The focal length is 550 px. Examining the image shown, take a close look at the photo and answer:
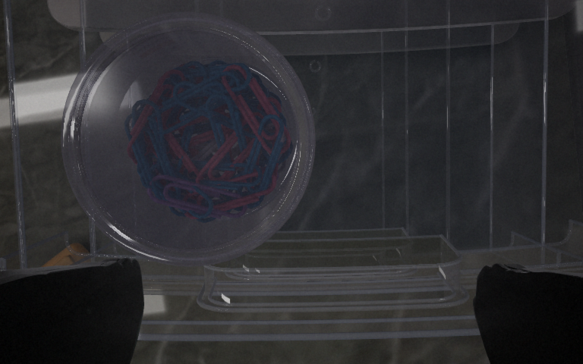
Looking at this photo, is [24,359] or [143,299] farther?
[143,299]

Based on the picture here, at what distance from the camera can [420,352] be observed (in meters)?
0.33

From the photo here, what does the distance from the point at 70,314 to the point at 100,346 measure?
15 mm

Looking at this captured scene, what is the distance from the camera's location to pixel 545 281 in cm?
8.3

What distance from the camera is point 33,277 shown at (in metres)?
0.07

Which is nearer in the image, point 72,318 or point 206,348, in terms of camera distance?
point 72,318

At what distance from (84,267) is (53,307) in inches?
0.40

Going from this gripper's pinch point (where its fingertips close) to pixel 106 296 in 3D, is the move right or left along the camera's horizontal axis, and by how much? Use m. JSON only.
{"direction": "left", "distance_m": 0.035}

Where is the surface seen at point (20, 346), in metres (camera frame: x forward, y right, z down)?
(0.065, -0.032, 0.019)

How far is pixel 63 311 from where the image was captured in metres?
0.08

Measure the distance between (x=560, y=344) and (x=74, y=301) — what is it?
7.1cm

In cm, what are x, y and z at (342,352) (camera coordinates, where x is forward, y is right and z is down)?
(33.2, 3.1, 10.3)

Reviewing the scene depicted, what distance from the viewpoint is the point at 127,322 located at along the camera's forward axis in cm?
10.4

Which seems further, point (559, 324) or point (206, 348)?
point (206, 348)

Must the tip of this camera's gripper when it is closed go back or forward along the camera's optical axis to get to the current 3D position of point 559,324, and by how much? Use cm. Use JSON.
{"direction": "back", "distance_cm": 2.6}

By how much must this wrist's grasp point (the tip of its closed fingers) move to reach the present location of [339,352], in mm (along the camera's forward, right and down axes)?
(226, 25, 92)

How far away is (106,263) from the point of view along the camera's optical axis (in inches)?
3.70

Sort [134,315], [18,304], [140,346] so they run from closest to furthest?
[18,304] < [134,315] < [140,346]

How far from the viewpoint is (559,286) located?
0.08 metres

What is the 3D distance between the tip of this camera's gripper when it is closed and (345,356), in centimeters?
24.7

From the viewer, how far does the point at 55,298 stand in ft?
0.24

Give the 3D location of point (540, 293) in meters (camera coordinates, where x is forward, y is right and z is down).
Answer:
(0.086, 0.039, 0.018)

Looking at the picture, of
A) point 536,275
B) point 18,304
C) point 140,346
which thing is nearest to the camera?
point 18,304

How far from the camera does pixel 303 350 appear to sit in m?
0.33

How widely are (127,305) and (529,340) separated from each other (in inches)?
2.81

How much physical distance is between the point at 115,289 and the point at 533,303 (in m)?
0.07
